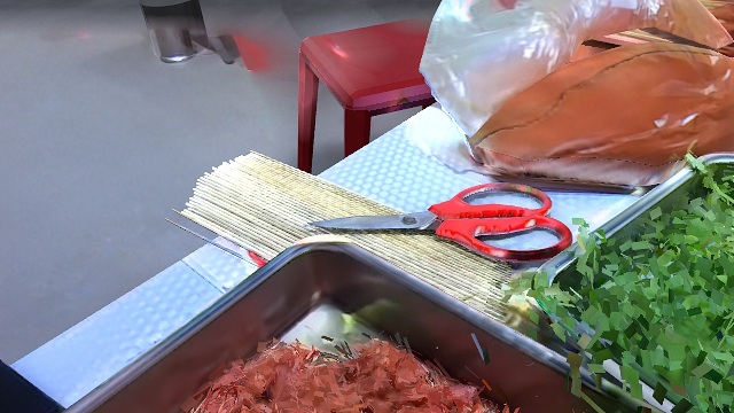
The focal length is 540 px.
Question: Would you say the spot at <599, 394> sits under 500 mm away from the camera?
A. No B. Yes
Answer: B. Yes

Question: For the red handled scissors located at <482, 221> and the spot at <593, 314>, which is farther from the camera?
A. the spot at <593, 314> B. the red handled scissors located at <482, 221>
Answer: B. the red handled scissors located at <482, 221>

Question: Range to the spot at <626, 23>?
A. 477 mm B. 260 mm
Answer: A. 477 mm

